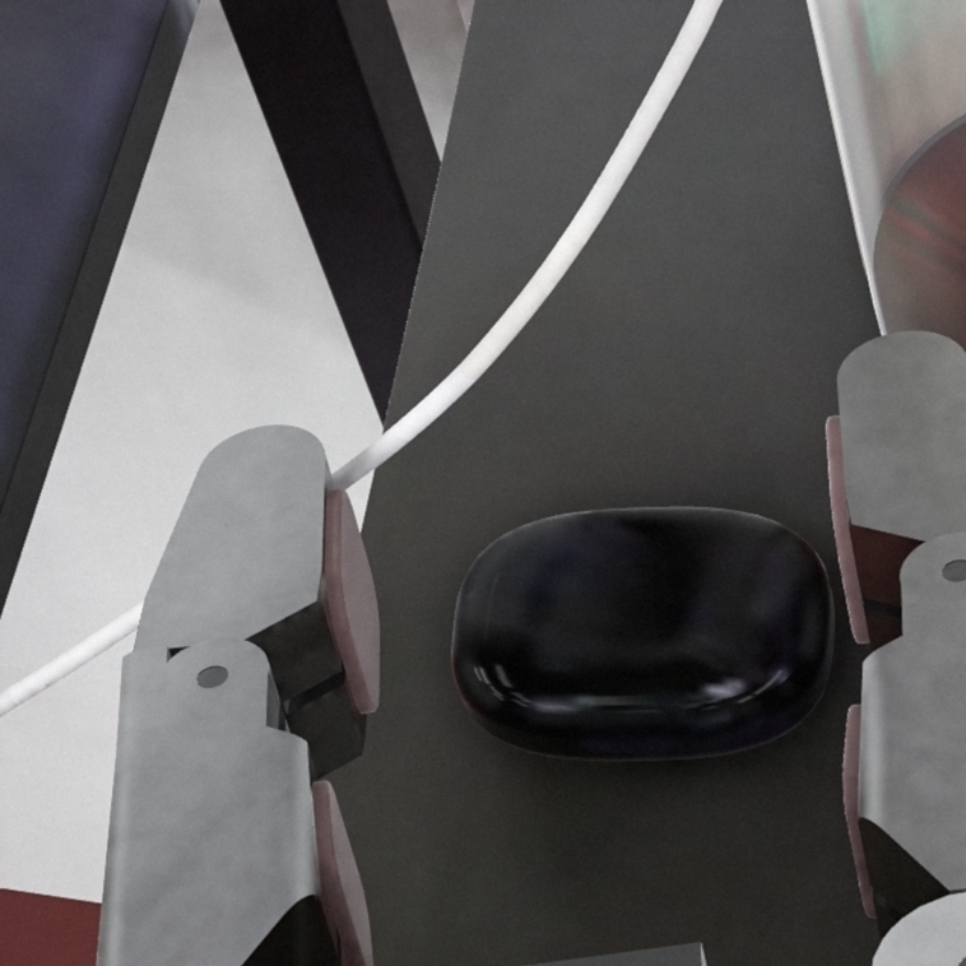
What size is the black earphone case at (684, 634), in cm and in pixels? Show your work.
Real size ≈ 6.4 cm
Edges: (452, 634), (834, 634)
Apparent size = 834 - 452 = 382 px
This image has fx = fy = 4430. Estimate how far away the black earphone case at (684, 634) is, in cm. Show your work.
Depth = focal length * real size / apparent size = 4430 * 6.4 / 382 = 74.2 cm
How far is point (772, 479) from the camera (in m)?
0.768
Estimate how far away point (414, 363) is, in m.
0.793
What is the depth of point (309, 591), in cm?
67.9
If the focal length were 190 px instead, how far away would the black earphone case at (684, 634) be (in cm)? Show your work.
Depth = focal length * real size / apparent size = 190 * 6.4 / 382 = 3.2 cm
